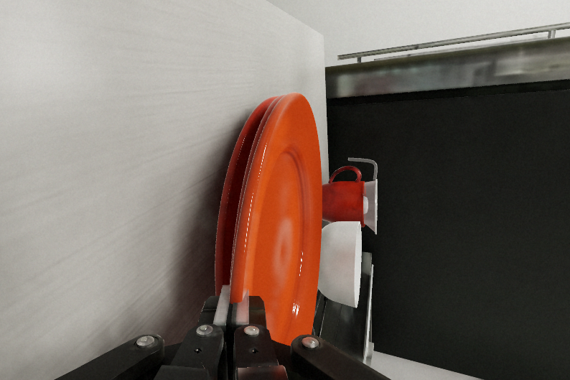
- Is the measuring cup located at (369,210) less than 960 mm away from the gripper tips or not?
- Yep
